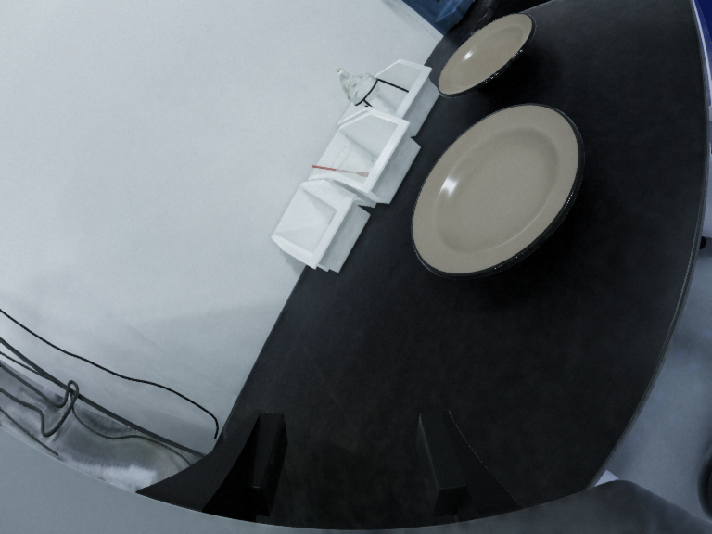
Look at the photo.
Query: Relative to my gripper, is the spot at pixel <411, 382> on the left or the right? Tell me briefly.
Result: Right, judging by the image.
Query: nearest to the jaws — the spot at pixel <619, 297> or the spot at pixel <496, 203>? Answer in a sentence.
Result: The spot at pixel <619, 297> sits closer.
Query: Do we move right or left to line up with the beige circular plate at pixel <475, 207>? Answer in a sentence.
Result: Pretty sure it's right.
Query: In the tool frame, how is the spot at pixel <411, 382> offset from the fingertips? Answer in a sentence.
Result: Move 0.065 m right, 0.108 m down and 0.201 m forward.
